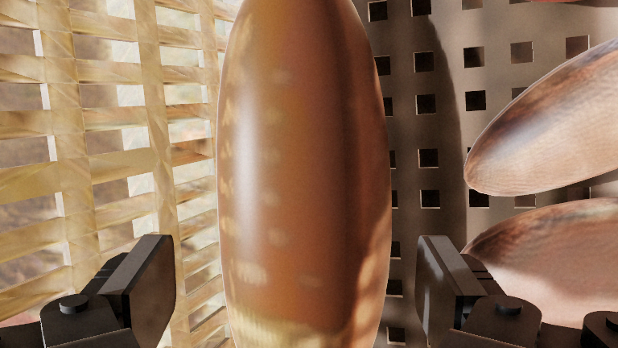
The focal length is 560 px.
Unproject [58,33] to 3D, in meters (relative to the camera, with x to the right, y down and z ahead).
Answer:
(-0.069, -0.038, 0.154)

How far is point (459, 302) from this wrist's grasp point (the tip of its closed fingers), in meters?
0.05

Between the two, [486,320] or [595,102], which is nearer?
[486,320]

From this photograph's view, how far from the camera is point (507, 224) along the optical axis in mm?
208

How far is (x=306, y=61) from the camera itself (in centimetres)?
20.7

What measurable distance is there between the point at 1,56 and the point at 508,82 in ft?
0.61

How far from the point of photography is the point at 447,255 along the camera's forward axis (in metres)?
0.13

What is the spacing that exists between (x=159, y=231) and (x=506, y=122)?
0.427 feet

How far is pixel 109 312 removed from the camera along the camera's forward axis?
0.10 metres

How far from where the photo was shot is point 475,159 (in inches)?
8.45

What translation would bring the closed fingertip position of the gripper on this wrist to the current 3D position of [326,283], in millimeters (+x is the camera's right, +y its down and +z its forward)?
(10, 16, 62)

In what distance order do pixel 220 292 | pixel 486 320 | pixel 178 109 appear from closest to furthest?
pixel 486 320
pixel 178 109
pixel 220 292

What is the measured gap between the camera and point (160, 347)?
0.21 metres

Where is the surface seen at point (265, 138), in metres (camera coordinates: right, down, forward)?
(-0.016, -0.013, 0.206)

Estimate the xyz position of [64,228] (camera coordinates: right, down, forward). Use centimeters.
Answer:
(-6.7, 1.5, 15.5)

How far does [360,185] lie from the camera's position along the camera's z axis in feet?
0.71

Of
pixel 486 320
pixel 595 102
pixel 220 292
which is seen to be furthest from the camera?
pixel 220 292

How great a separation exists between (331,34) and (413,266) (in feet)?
0.37

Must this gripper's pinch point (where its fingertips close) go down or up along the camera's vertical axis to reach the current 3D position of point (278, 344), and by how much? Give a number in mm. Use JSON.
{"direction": "down", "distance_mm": 40}

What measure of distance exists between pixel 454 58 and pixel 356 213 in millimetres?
81

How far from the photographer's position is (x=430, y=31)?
24.1cm

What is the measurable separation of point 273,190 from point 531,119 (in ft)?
0.31

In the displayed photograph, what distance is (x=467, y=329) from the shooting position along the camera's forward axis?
0.10 metres

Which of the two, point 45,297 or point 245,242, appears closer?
point 45,297

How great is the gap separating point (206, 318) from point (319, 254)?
0.05m

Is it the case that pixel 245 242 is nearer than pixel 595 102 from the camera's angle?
No

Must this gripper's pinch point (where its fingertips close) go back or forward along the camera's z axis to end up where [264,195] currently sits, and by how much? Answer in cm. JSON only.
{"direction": "forward", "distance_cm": 5.7}
